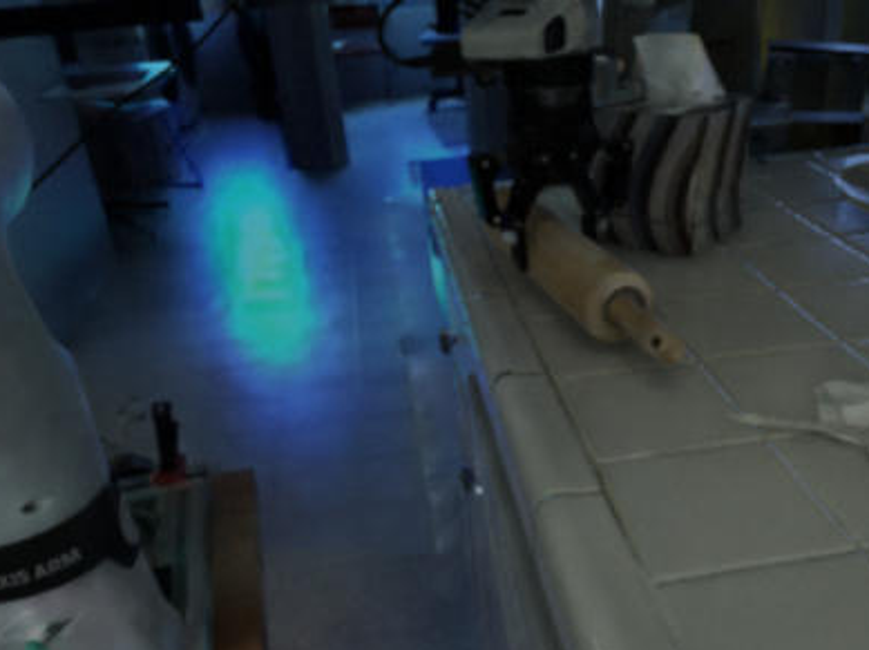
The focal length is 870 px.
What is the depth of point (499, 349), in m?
0.663
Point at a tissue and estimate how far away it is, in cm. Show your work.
Position in the image: (691, 74)
Edges: (641, 76), (709, 61)
Size in pixels = √((709 − 641)² + (76 − 61)²) = 70 px
Real size ≈ 6.6 cm
Depth = focal length × real size / size in pixels = 870 × 6.6 / 70 = 82.0 cm
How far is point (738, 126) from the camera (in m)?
0.821
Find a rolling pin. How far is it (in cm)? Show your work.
Position in the image: (604, 289)
Edges: (578, 321), (621, 261)
Size in pixels = √((621 − 578)² + (321 − 261)²) = 74 px
Real size ≈ 5.5 cm
Depth = focal length × real size / size in pixels = 870 × 5.5 / 74 = 64.7 cm
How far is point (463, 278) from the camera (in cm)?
81.0
